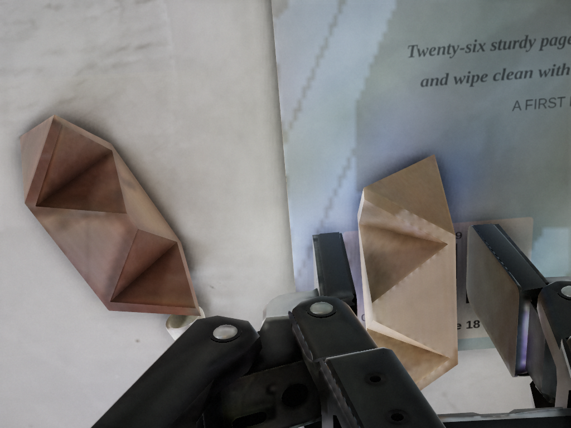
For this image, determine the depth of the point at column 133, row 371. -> ~8.3in
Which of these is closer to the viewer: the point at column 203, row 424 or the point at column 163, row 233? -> The point at column 203, row 424
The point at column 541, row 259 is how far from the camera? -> ~7.1in
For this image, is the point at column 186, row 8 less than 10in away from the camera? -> Yes
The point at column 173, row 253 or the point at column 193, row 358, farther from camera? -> The point at column 173, row 253
